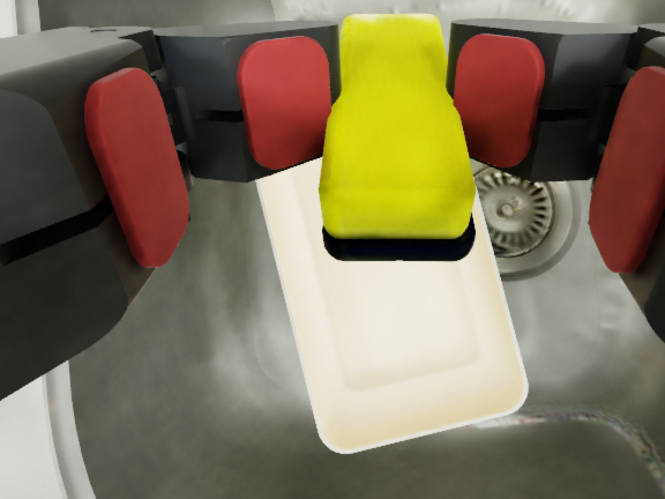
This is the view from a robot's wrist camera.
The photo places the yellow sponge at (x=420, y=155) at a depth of 11.3 centimetres.
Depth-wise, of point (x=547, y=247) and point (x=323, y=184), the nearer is point (x=323, y=184).
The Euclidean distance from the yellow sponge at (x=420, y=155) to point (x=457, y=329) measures 24.2 centimetres.
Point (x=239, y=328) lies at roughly 34.7 centimetres from the camera.
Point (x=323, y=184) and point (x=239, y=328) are 26.2 centimetres apart.
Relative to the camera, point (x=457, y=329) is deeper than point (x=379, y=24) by 15.5 centimetres.
